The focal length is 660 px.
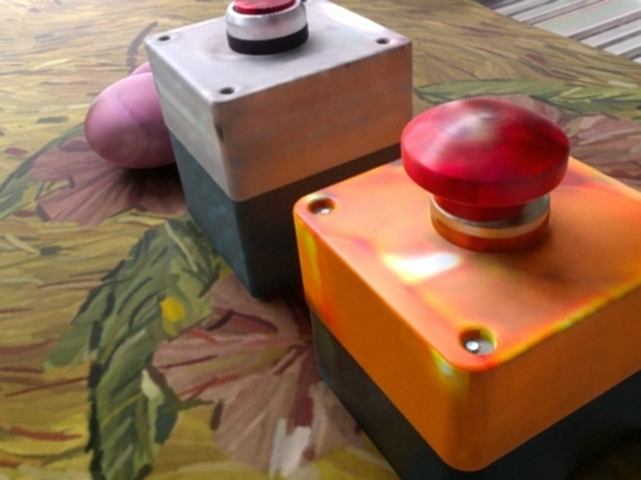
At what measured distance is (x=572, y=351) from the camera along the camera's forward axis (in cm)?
14.0

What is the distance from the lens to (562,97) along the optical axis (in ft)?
1.154

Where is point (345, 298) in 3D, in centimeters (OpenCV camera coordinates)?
(0.6, 1.5, 16.5)

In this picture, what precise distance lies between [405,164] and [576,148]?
0.188m

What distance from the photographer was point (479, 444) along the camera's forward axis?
14.1 centimetres

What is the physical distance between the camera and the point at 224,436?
0.649 feet

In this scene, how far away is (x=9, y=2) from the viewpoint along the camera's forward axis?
591mm

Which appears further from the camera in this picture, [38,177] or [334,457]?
[38,177]

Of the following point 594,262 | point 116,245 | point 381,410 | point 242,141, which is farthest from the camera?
point 116,245

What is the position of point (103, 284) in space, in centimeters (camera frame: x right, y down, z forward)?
(-8.5, 1.8, 26.1)

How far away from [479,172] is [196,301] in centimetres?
14.1

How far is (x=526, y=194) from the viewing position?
0.138 meters

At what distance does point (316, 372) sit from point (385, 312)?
0.247 feet

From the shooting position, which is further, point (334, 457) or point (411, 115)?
point (411, 115)

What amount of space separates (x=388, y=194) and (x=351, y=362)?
0.047 meters

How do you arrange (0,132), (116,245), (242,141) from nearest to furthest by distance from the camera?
(242,141) < (116,245) < (0,132)

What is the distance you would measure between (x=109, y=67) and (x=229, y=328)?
0.915 ft

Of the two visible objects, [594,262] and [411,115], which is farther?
[411,115]

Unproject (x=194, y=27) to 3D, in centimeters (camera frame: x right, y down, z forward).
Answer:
(-4.8, -8.1, 25.1)

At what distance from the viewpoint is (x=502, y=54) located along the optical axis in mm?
403

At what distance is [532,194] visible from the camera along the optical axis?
139 mm

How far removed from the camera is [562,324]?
0.440 feet

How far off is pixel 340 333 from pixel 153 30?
15.30 inches
